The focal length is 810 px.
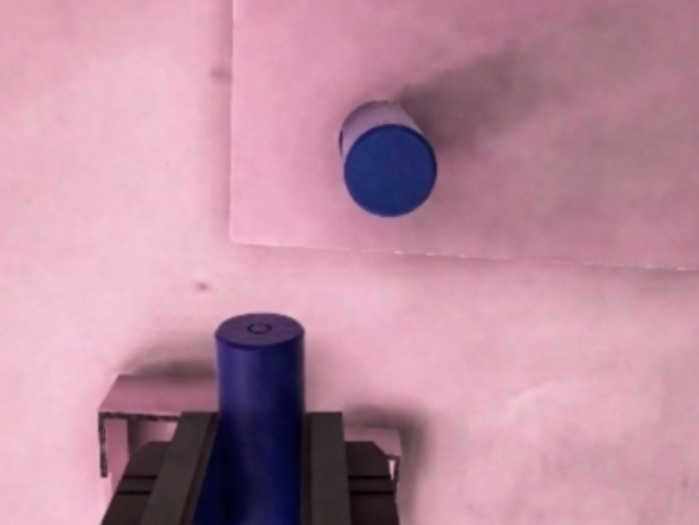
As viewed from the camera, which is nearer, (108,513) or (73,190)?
(108,513)

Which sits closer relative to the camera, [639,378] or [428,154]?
[428,154]

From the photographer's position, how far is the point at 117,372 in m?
0.198

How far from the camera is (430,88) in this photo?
0.166 metres

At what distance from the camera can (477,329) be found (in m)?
0.196

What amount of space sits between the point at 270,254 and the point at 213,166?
0.93 inches

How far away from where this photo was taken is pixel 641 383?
201 millimetres

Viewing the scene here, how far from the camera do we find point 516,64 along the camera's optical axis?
0.541 ft

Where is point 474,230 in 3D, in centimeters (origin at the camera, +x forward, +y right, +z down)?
(17.4, 2.6, -0.7)

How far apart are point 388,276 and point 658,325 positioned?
66 millimetres

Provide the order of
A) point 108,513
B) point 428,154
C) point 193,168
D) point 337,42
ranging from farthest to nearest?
point 193,168 → point 337,42 → point 428,154 → point 108,513

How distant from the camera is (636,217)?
0.571 feet

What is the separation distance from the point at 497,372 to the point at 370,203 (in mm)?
80

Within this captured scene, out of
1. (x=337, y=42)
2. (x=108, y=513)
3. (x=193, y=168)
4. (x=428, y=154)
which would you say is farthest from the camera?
(x=193, y=168)

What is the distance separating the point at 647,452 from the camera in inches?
8.12

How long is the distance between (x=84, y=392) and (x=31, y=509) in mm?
39

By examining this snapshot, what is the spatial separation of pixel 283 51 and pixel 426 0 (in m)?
0.029

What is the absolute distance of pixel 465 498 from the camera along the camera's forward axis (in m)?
0.209

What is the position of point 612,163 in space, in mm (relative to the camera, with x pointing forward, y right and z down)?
(171, 54, -20)

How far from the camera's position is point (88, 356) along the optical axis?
196 millimetres

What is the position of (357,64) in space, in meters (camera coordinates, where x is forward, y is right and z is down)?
(0.164, 0.002, -0.039)

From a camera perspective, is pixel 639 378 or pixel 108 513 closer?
pixel 108 513

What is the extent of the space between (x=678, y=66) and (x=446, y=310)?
0.232ft
